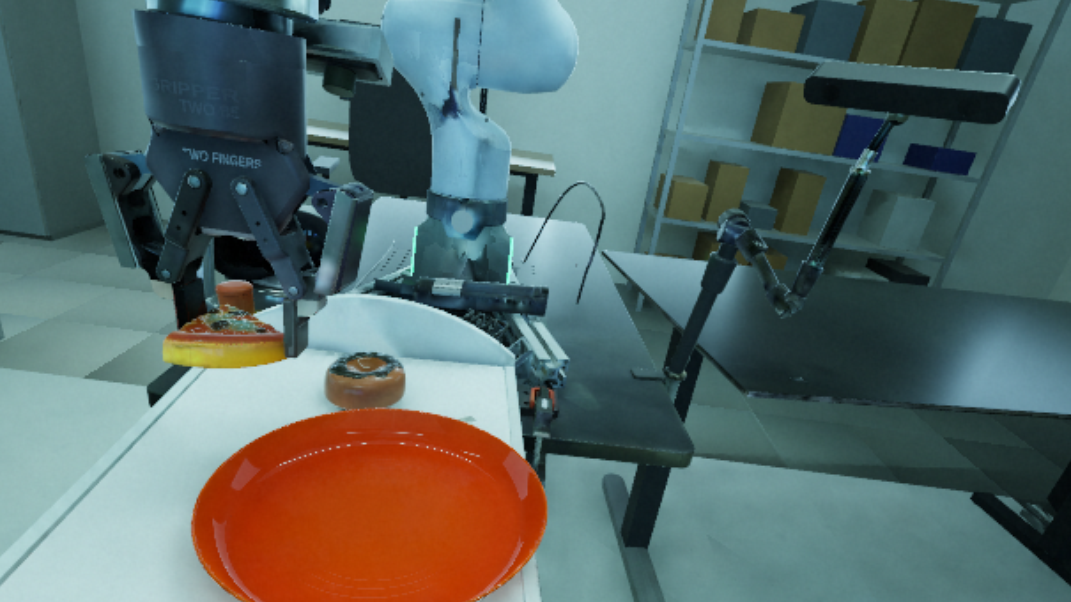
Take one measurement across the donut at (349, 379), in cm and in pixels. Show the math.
Actual span ≈ 5.8 cm
Edge pixels: (323, 380), (404, 380)
Span in the image = 404 - 323 = 81 px
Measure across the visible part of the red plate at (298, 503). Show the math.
Actual span ≈ 18.1 cm
Edge pixels: (191, 521), (546, 521)
Span in the image = 546 - 191 = 355 px
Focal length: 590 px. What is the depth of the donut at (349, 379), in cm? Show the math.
Distance from the camera = focal length × actual span / span in the image = 590 × 5.8 / 81 = 42.2 cm
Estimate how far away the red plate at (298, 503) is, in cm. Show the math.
Distance from the camera = focal length × actual span / span in the image = 590 × 18.1 / 355 = 30.1 cm
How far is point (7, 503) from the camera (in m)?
1.393
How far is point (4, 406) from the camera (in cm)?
173.2
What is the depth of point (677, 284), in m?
1.315
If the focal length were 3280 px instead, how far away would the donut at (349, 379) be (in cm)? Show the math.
Distance from the camera = focal length × actual span / span in the image = 3280 × 5.8 / 81 = 234.9 cm
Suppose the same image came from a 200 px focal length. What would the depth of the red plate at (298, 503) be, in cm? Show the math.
Distance from the camera = focal length × actual span / span in the image = 200 × 18.1 / 355 = 10.2 cm
